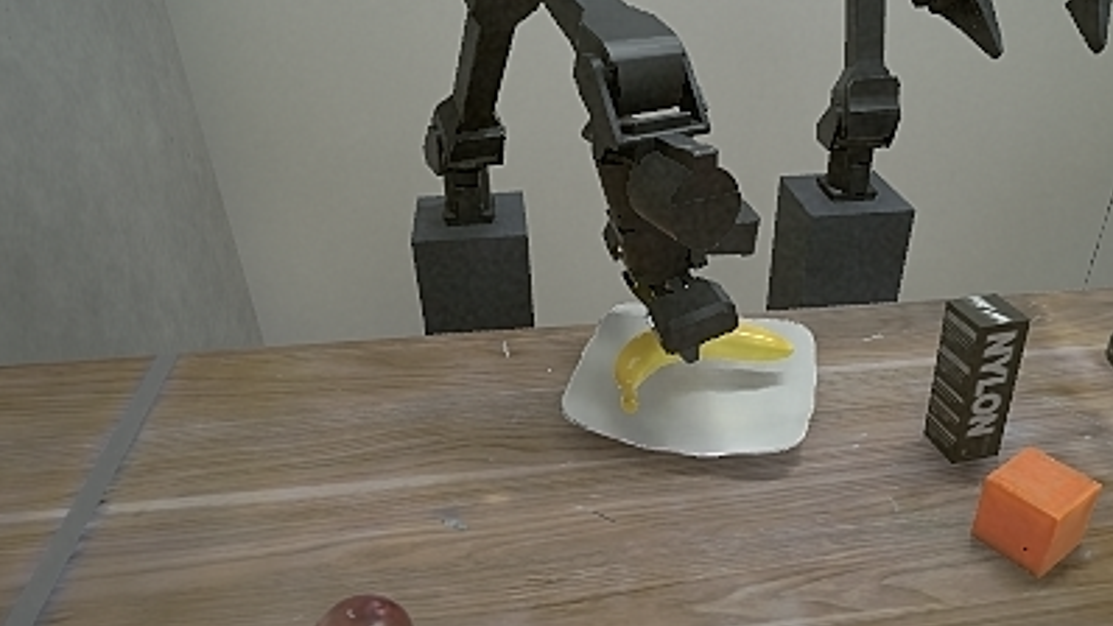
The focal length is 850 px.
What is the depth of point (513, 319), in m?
1.099
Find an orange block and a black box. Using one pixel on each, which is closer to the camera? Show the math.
Orange block: pixel (1047, 496), depth ≈ 56.7 cm
Black box: pixel (982, 392), depth ≈ 64.0 cm
Compare the depths: 56.7 < 64.0
Closer to the camera: orange block
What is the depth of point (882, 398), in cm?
75.1
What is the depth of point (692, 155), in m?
0.551
